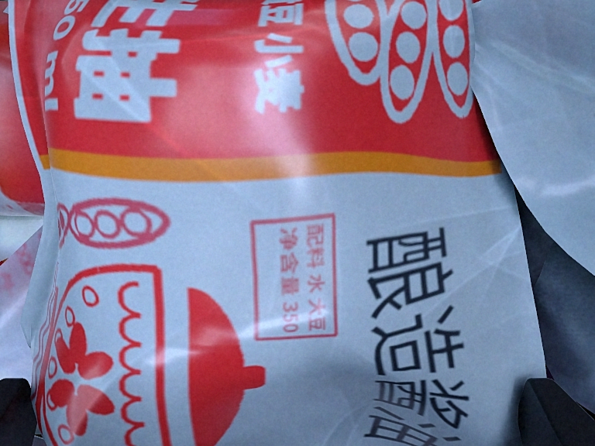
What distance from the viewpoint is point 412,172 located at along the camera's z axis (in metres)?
0.110

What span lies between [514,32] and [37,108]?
0.293 feet

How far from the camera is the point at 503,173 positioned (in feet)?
0.407

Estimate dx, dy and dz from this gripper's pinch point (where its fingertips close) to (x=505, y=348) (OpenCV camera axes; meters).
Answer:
(0.040, -0.009, 0.000)

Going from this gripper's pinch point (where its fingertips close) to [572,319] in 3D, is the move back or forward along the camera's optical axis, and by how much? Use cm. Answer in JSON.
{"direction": "forward", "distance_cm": 4.4}

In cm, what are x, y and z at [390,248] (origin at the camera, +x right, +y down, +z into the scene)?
(1.5, 0.4, 10.6)

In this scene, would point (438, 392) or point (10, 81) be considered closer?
point (438, 392)

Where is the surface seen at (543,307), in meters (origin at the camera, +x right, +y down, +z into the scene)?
(0.062, 0.021, 0.166)

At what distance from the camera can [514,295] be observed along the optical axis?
0.122 m

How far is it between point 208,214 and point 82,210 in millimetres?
19

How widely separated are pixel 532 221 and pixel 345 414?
66 mm

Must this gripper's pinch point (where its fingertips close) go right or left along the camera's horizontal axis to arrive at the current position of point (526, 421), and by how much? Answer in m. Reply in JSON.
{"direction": "right", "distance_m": 0.043}

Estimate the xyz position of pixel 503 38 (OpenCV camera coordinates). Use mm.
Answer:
(36, -33, 117)

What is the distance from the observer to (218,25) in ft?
0.336

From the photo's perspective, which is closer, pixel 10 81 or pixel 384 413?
pixel 384 413

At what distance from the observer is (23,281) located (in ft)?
0.574

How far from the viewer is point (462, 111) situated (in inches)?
4.70

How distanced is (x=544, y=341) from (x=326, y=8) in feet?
0.358

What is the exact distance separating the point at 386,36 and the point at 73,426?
8.0cm

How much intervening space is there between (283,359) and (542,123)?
0.062m

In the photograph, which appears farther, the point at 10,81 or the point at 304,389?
the point at 10,81

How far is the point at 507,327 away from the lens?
11.9 cm

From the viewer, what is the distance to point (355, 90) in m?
0.106

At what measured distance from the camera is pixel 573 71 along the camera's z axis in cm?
11.2

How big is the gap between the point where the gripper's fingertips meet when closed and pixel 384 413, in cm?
1.9
